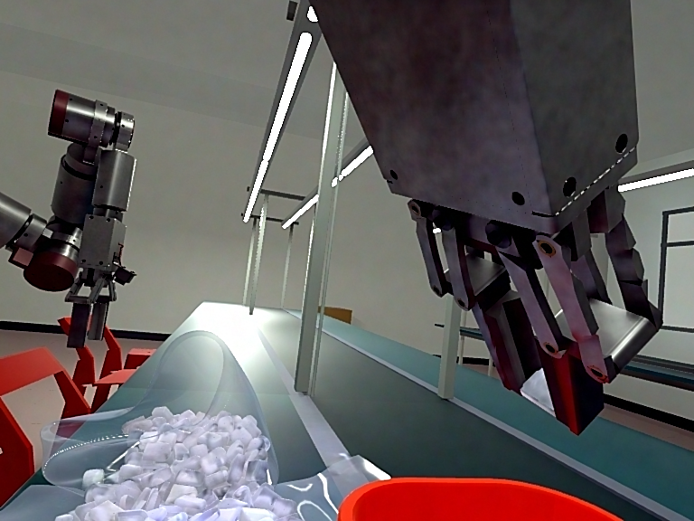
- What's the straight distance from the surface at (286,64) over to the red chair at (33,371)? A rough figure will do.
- 123 centimetres
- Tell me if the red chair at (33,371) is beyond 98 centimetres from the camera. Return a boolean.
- True
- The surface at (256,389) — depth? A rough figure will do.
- 108 centimetres
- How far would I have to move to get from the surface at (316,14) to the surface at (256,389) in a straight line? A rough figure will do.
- 105 centimetres
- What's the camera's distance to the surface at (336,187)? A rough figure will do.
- 114 centimetres
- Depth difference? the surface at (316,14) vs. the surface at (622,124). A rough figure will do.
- 3 centimetres
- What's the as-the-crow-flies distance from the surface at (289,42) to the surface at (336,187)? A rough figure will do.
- 47 centimetres
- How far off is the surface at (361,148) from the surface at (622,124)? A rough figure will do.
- 198 centimetres
